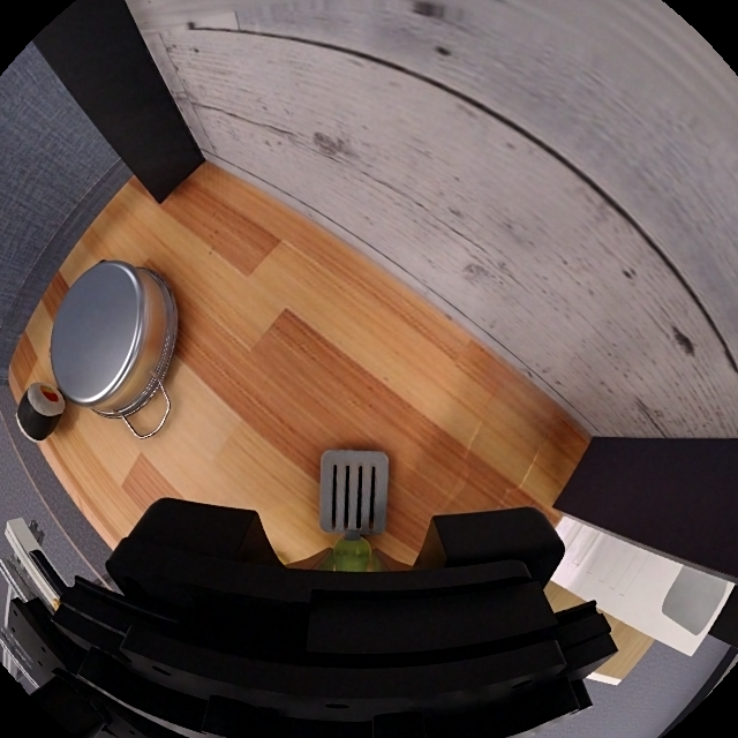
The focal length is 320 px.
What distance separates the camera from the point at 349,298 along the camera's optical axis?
0.557ft

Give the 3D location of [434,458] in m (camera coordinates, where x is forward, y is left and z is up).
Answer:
(0.159, -0.033, -0.046)

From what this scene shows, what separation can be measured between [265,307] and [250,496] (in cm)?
10.1

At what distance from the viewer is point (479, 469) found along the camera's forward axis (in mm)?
159

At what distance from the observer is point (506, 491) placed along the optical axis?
157mm

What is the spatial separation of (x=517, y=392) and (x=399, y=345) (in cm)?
7.0

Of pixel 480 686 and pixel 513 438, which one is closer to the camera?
pixel 480 686

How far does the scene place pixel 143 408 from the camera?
0.515 ft

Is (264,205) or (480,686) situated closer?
(480,686)

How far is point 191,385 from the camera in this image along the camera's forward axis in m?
0.160

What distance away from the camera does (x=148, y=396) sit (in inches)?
6.10

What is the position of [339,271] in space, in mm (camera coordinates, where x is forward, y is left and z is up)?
(172, 16, 53)

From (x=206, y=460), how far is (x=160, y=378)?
0.175 feet

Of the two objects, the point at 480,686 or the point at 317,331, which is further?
the point at 317,331

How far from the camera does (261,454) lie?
0.156 meters

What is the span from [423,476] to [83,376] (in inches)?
7.60

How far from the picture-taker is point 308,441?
0.158 m
